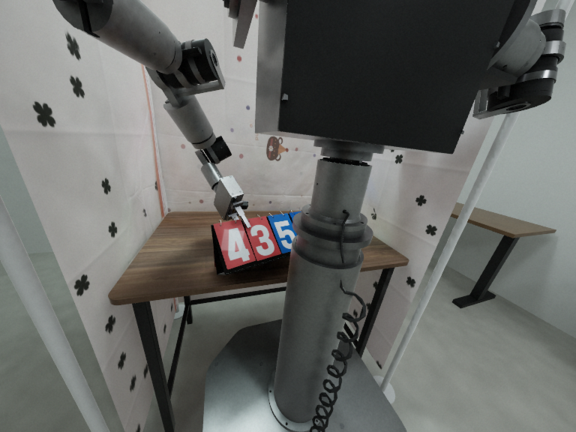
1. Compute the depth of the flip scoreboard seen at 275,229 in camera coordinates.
617 mm
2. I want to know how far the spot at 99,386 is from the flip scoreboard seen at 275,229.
1140 mm
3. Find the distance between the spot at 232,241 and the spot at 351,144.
396 mm
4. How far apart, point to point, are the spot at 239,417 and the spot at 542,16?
1182 mm
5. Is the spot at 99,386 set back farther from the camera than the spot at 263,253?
yes
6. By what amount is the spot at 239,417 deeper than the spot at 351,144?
261 mm
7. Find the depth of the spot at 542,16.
363 mm
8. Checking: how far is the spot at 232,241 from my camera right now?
530 mm
